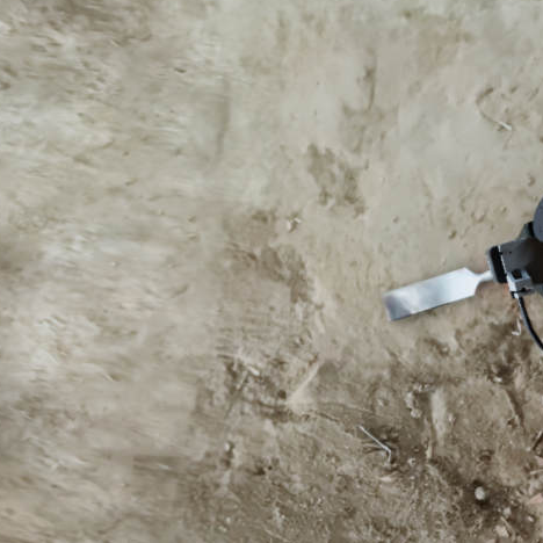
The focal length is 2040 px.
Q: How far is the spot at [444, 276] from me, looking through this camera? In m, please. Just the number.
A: 2.34
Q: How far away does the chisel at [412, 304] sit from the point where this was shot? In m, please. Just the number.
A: 2.34
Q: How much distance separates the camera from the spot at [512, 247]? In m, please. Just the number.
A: 2.19
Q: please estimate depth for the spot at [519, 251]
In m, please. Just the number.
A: 2.20
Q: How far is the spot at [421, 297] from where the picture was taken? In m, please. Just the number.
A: 2.34
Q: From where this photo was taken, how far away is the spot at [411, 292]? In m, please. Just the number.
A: 2.35
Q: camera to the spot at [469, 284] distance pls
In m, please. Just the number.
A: 2.33
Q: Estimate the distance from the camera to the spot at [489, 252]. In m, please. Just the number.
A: 2.20
